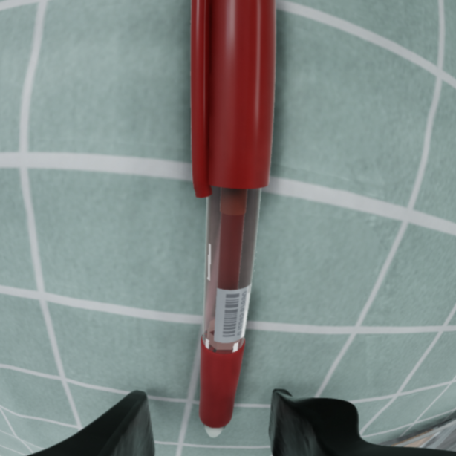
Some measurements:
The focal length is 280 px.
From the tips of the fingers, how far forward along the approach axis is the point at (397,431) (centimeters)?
3.3
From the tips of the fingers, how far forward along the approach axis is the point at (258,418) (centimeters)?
1.6
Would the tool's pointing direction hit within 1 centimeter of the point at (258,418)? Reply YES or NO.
NO
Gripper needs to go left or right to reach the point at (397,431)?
right
